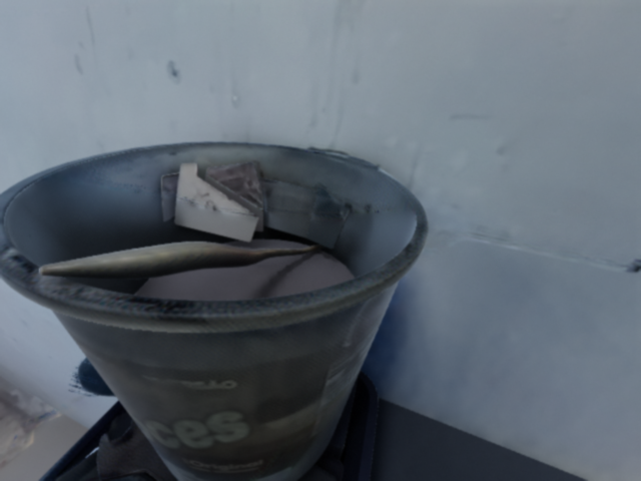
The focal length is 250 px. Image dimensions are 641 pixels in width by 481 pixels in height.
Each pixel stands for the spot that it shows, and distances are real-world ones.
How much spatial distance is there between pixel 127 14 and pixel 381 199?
227 mm

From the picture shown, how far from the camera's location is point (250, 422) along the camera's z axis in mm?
83

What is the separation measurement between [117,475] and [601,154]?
0.321 metres

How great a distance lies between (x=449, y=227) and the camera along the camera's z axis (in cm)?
16.9

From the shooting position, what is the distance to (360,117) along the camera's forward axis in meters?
0.158

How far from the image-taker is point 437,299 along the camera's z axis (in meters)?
0.194

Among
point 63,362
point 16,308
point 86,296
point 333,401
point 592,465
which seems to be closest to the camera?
point 86,296

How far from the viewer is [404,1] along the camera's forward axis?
0.129m

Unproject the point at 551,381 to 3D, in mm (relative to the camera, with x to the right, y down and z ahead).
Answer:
(179, 109, 191)

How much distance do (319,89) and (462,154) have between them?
97 millimetres

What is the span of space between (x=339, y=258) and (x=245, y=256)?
10.0 centimetres

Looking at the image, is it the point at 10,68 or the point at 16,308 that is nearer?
the point at 10,68

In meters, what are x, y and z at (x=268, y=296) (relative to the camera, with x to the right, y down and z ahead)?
(-0.024, 0.026, 0.117)

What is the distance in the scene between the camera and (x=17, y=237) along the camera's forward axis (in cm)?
7.0

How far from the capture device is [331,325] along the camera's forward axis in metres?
0.068

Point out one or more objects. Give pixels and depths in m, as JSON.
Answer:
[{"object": "slender tapered stick", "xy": [186, 255], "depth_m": 0.071}]

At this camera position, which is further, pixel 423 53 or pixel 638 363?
pixel 638 363

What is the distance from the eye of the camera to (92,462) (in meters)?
0.154
